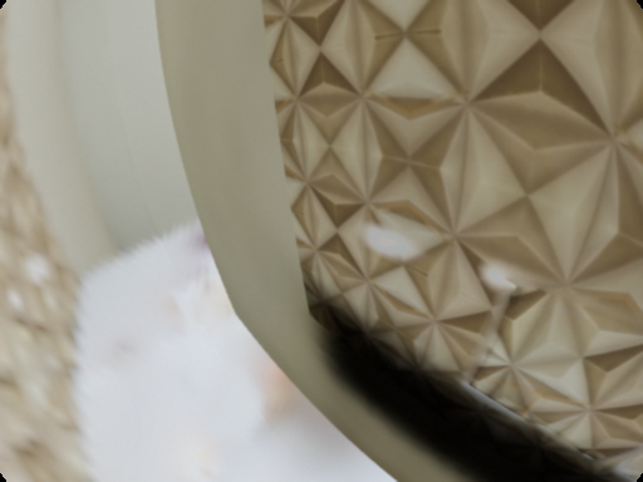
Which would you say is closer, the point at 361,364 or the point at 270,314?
the point at 361,364

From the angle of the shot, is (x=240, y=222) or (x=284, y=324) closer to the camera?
(x=240, y=222)

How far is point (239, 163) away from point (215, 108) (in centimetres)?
13.7

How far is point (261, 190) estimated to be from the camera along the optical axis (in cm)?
46.1

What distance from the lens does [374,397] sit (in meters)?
0.462

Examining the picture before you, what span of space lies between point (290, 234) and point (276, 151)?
0.451 ft

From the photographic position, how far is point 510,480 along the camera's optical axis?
0.230 meters

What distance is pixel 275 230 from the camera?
0.484 m

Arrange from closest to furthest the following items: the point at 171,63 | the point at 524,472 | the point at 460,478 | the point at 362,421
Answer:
the point at 524,472 → the point at 460,478 → the point at 362,421 → the point at 171,63

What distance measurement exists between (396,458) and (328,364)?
34.4 cm

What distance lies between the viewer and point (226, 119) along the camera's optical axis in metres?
0.462

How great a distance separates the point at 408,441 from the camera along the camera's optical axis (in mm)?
434

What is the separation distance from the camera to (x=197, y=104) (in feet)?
1.857

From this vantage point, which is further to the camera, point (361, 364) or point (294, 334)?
point (294, 334)

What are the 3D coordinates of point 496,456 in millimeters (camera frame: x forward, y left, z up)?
(244, -248, -305)

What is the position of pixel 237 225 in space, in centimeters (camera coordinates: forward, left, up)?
(65.9, 20.8, 3.9)

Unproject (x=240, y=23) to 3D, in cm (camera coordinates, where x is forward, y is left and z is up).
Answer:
(29.8, 11.8, 31.8)

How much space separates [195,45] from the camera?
0.450 m

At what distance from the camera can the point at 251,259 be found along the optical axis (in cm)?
68.3

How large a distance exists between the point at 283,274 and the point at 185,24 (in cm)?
64.6

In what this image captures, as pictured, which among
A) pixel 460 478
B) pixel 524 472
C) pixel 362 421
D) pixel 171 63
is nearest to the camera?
pixel 524 472

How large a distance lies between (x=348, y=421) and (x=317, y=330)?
388mm

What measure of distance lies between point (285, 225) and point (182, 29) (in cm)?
58.0
